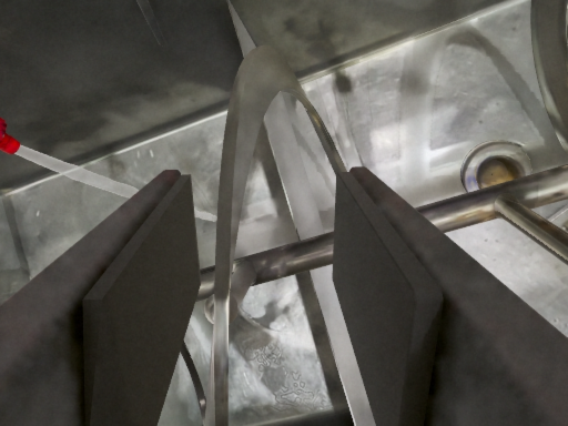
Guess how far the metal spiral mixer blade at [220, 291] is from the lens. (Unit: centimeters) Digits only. 21.9
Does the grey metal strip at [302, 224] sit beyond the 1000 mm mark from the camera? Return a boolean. False
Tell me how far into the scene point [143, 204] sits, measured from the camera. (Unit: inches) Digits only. 2.6
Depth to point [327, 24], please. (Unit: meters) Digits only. 0.568
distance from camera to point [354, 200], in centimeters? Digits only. 7.0
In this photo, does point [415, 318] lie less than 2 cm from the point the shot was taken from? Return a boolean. False
